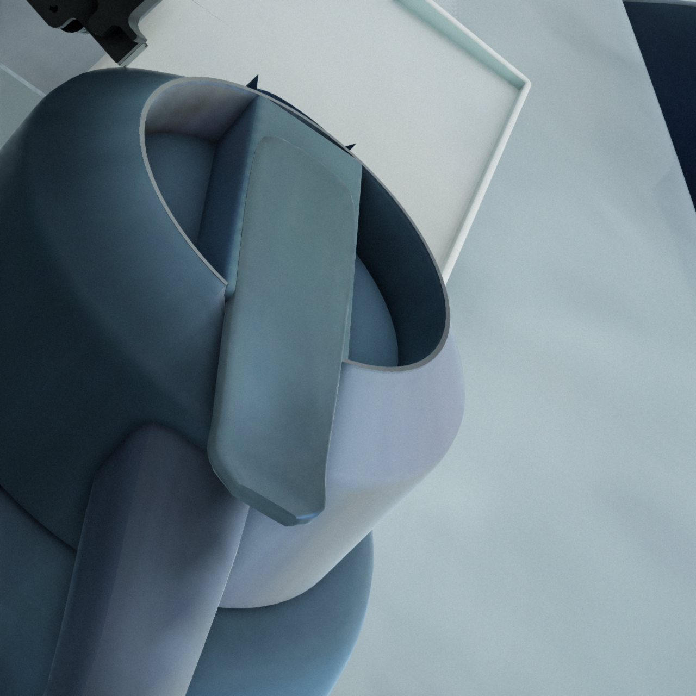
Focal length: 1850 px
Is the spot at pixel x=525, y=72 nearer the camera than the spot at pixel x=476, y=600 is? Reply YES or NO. NO.
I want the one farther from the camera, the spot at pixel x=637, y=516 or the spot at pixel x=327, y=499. The spot at pixel x=637, y=516, I'd say.
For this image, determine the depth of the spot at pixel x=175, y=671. I'd estimate 0.269 m.
